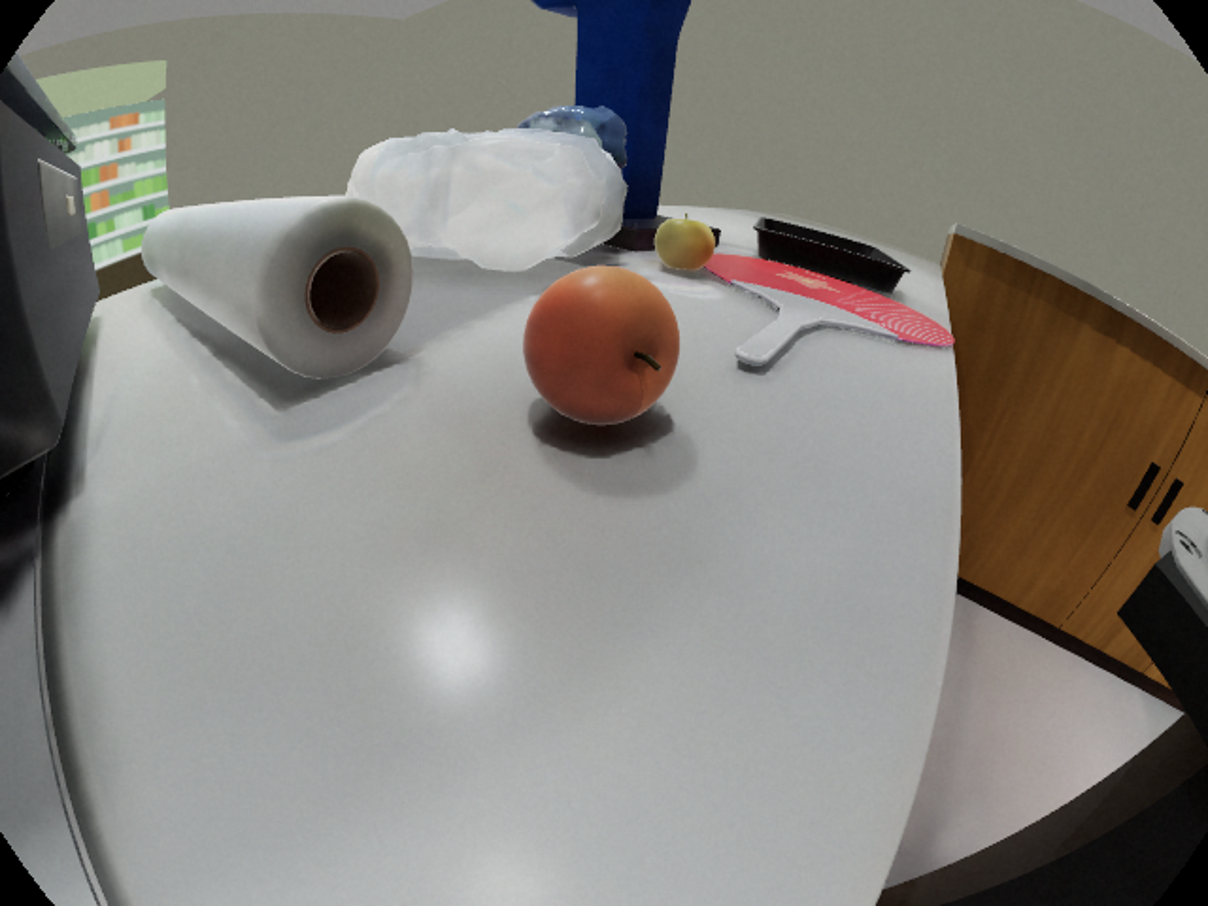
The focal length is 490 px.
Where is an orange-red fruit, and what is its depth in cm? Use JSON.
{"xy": [612, 335], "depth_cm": 12.2}
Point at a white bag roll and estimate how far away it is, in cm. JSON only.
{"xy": [259, 278], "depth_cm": 11.9}
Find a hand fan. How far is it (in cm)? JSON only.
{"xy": [884, 319], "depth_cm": 32.2}
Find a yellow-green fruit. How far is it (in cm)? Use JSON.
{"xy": [691, 242], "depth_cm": 33.5}
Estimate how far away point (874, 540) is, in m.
0.117
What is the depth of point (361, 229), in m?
0.143
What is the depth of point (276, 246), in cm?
11.9
